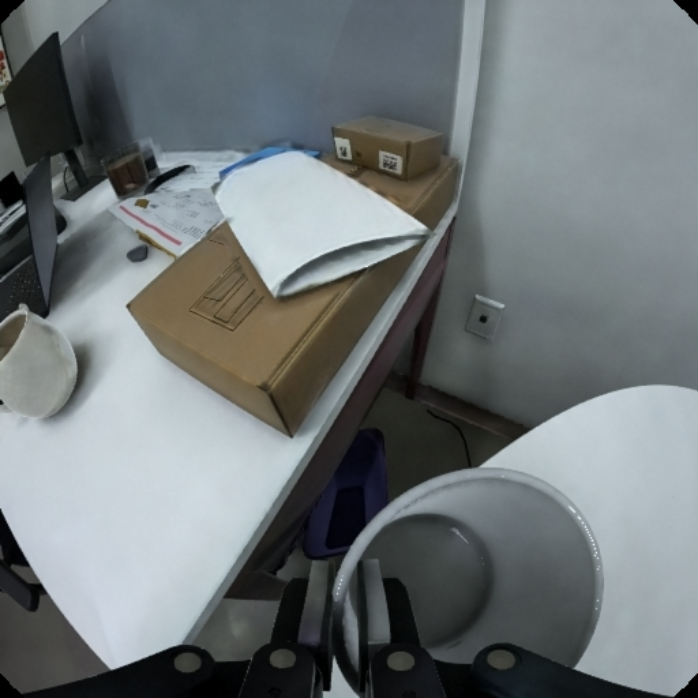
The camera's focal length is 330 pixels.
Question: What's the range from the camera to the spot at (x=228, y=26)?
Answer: 36.8 cm.

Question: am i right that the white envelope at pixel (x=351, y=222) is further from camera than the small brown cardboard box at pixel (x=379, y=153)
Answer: No.

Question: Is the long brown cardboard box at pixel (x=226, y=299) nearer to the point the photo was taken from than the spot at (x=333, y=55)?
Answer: Yes.

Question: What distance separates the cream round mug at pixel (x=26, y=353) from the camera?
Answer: 21.7 cm.

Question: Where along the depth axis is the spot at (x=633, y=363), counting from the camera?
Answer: 54.5 cm.

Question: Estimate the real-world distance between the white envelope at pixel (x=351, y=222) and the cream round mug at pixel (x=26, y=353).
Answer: 34.9 cm.

